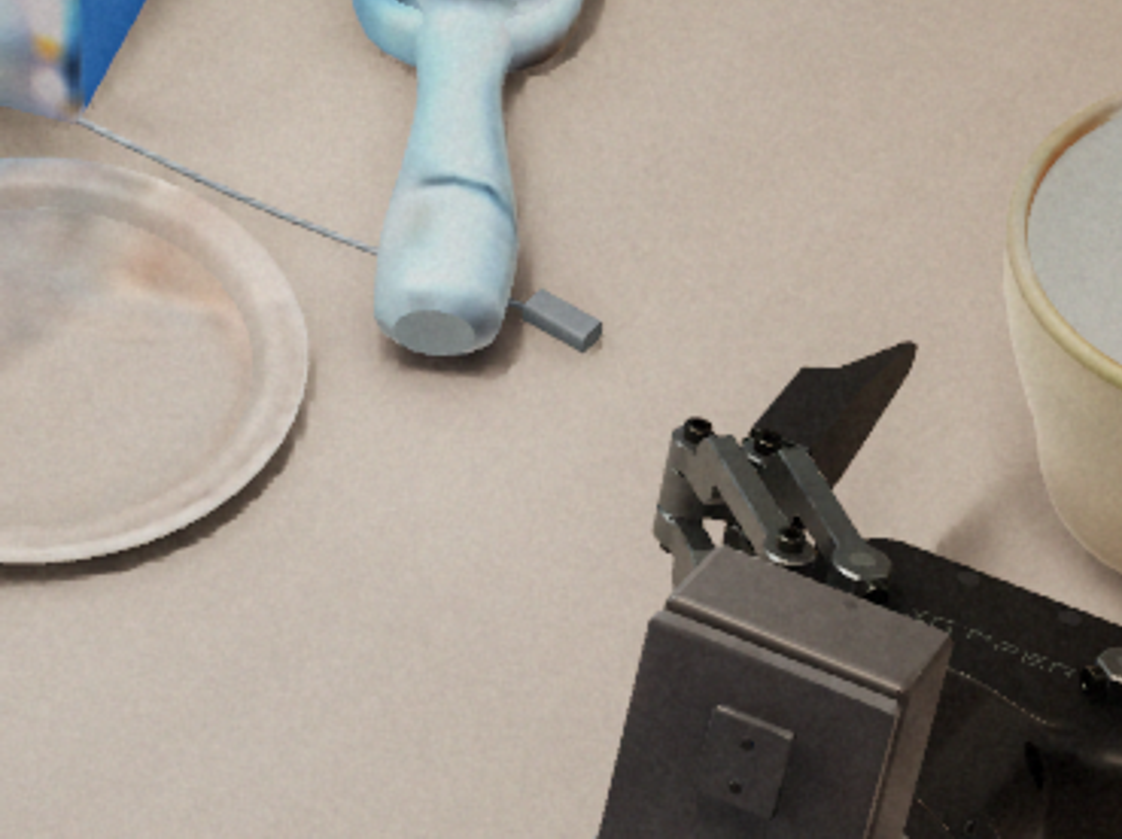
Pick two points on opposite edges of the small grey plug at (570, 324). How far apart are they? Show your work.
Physical size ~ 1.7 cm
Edges: (526, 300), (597, 340)
Size in pixels = sqrt((597 - 526)**2 + (340 - 300)**2) = 81 px
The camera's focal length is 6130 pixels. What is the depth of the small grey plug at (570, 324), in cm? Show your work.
Distance from the camera = focal length * physical size / size in pixels = 6130 * 1.7 / 81 = 128.7 cm
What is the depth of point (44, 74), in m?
1.264
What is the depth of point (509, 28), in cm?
128.5
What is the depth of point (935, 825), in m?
1.017
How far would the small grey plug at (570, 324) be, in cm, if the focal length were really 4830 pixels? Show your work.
Distance from the camera = focal length * physical size / size in pixels = 4830 * 1.7 / 81 = 101.4 cm
